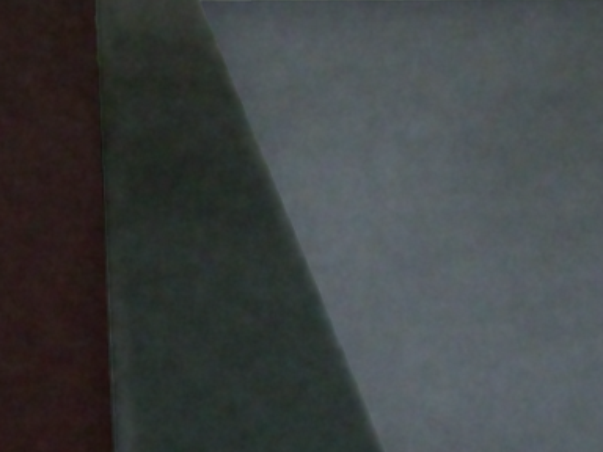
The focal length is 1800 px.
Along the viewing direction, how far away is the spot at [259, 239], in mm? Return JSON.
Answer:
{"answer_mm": 46}
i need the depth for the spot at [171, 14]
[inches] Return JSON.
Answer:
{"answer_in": 2.5}
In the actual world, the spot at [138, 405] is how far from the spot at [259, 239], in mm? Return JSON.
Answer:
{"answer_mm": 9}
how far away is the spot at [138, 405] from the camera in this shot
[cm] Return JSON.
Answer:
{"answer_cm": 3.8}
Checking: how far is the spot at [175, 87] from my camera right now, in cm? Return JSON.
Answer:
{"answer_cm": 5.6}
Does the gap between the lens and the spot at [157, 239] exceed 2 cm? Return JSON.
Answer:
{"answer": true}
